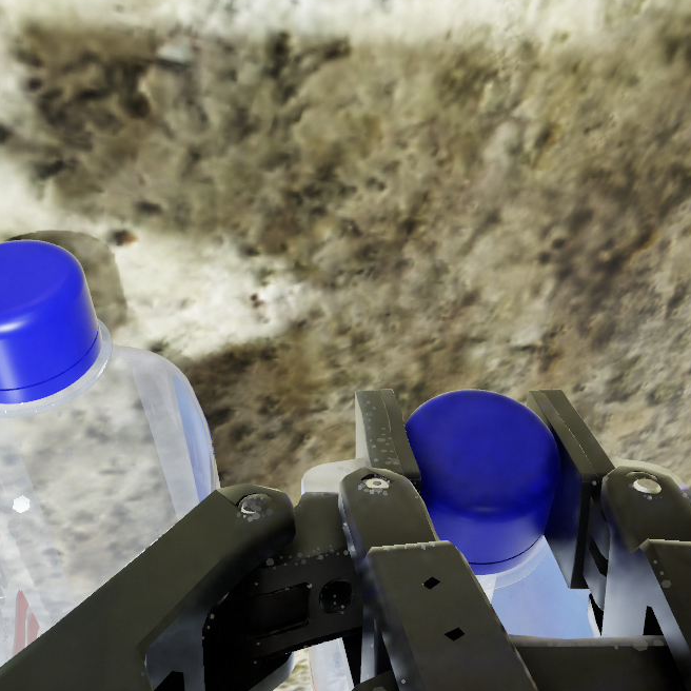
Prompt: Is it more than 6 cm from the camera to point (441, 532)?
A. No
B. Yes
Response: B

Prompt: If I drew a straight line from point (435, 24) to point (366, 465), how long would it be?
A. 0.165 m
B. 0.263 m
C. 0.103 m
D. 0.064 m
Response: C

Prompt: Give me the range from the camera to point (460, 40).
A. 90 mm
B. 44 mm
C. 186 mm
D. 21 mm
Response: C

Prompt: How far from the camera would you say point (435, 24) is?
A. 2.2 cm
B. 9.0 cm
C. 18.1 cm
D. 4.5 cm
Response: C

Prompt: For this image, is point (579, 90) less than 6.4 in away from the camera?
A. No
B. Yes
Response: A

